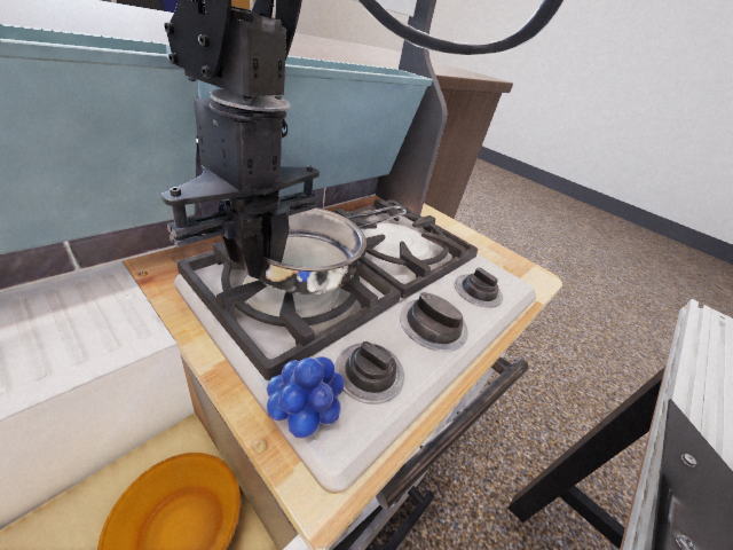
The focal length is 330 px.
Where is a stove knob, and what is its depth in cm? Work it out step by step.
Location: (435, 312)
Opposite edges: (413, 304), (460, 336)
Size in pixels = √((460 - 413)² + (336 - 304)²) = 57 px
True size ≈ 4.5 cm
Distance = focal length × true size / size in pixels = 330 × 4.5 / 57 = 26.1 cm
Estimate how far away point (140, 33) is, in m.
0.373
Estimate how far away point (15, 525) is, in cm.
21.6
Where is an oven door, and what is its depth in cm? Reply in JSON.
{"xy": [401, 531], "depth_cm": 50.2}
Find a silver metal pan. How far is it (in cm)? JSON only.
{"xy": [308, 257], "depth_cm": 28.4}
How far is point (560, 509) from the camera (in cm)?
70.1
